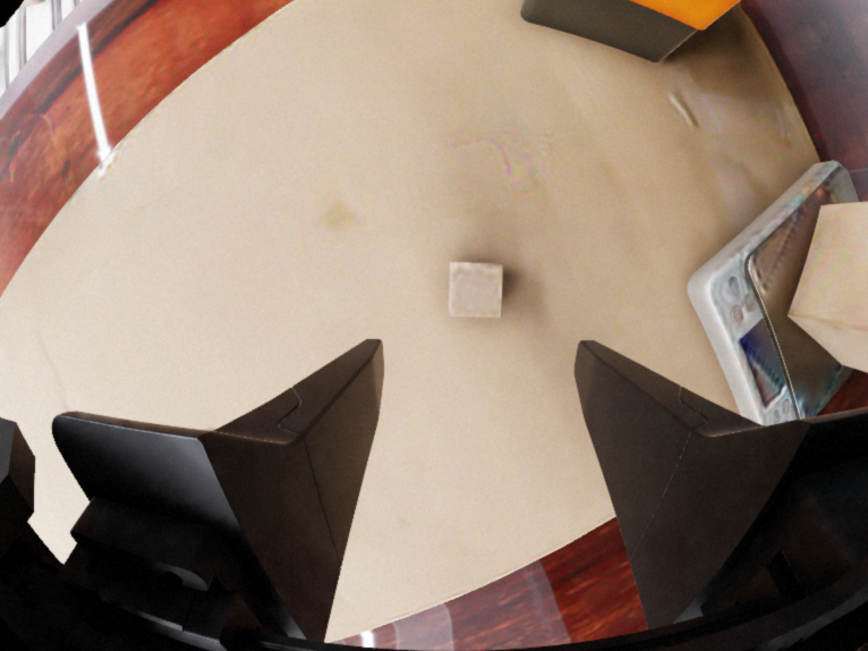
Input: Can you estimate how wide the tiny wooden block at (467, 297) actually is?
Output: Looks like 18 mm.
